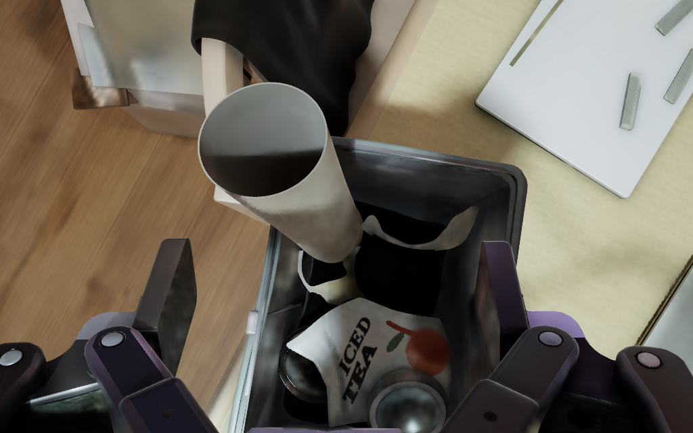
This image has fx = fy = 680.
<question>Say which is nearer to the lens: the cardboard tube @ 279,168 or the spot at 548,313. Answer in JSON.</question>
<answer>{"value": "spot at 548,313"}</answer>
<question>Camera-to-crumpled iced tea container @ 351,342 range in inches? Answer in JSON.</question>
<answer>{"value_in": 18.4}</answer>
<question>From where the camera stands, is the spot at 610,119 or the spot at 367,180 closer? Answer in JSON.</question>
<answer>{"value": "spot at 367,180"}</answer>
